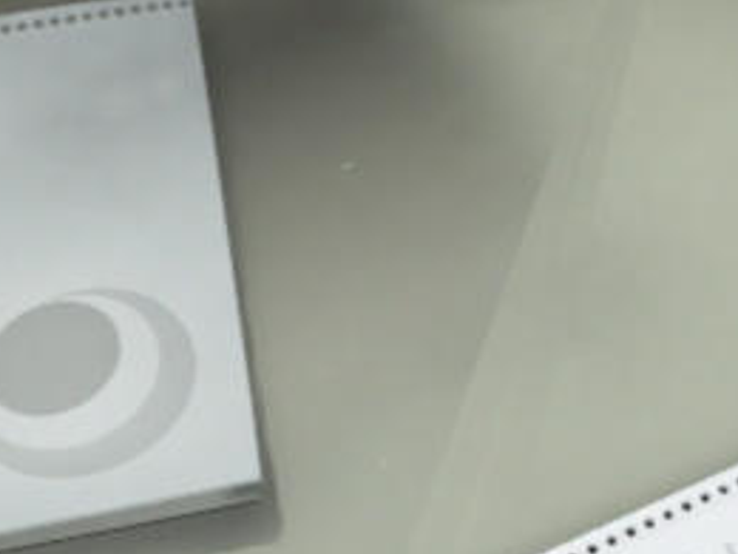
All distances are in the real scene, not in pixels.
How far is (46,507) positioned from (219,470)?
4.9cm

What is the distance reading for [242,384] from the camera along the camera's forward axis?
40.2 centimetres

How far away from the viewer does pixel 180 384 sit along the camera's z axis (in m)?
0.40

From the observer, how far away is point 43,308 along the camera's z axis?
0.42 meters

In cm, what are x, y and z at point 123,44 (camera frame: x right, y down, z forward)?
(-9.1, -8.7, 48.6)

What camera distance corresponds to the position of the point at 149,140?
463mm

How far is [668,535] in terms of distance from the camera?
361mm

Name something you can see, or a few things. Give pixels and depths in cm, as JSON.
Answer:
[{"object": "grey-white booklet", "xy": [66, 370], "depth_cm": 41.0}]

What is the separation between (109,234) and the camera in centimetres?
44.1

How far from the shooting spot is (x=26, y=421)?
15.77 inches

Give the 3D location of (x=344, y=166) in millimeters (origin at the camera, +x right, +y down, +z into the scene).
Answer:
(-8, -39, 455)

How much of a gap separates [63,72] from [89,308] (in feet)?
0.34

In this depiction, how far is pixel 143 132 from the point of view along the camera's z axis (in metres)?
0.47
